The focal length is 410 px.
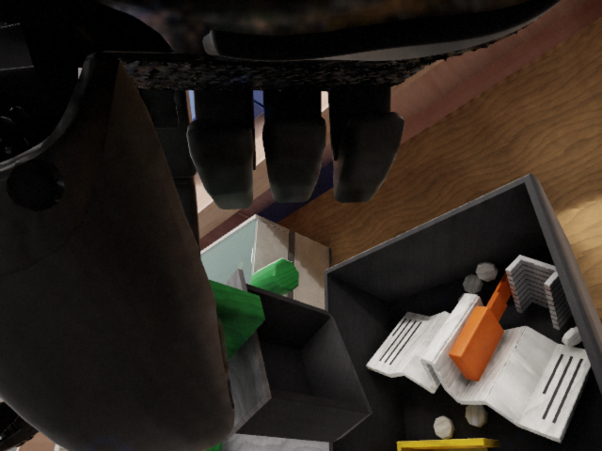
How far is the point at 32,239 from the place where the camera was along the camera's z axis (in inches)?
1.54

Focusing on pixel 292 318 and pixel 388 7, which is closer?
pixel 388 7

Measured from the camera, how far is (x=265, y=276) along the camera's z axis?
273 millimetres

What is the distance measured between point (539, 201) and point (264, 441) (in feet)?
0.928

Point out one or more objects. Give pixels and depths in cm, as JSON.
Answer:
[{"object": "staples", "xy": [530, 285], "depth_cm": 20.9}, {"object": "small octagonal disc", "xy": [483, 273], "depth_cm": 23.9}, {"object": "orange block", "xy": [473, 357], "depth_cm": 19.8}, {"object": "crumpled sheet", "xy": [557, 379], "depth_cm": 18.6}]

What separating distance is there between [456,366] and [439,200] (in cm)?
13.2

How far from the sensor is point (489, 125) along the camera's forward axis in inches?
11.43

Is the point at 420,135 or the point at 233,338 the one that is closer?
the point at 233,338

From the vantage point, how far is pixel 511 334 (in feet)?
0.693

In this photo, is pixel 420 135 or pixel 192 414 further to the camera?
pixel 420 135

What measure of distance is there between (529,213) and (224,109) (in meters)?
0.162

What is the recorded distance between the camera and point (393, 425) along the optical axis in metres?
0.244

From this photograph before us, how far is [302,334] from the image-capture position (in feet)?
0.679

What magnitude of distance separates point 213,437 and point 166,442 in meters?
0.012

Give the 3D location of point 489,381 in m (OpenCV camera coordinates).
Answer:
(0.088, 0.073, 0.193)

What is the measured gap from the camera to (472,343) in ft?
0.653

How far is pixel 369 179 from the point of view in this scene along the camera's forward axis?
0.120 metres

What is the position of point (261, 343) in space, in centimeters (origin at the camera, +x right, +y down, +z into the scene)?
(-1.9, 5.6, 19.5)
